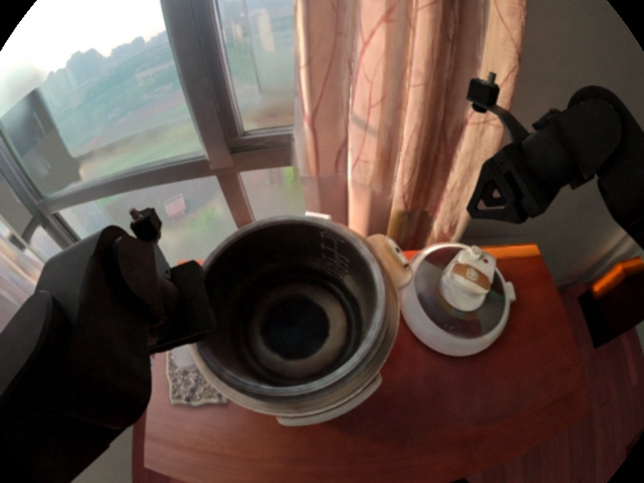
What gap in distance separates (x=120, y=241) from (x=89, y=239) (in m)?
0.021

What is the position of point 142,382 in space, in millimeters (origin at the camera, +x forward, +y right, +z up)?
(95, -92, -72)

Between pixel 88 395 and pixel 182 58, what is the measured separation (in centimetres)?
56.2

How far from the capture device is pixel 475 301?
43.4cm

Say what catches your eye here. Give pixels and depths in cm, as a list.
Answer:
- pot (309,288): 44.3 cm

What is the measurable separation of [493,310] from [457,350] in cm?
11.4

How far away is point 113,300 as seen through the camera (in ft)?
0.328

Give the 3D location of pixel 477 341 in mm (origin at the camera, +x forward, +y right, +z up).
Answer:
(404, 297, -191)

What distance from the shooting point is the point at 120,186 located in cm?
59.5

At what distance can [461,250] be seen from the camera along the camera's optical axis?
51.3 cm

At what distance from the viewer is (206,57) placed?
1.277 feet

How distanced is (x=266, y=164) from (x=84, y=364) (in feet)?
1.932

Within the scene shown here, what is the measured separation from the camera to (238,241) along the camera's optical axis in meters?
0.356

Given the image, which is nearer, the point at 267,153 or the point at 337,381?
the point at 337,381

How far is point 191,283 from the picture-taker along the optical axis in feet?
0.664

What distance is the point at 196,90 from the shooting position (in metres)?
0.434

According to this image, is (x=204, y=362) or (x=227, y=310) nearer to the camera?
(x=204, y=362)

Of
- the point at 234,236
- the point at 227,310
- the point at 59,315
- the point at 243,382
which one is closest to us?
the point at 59,315
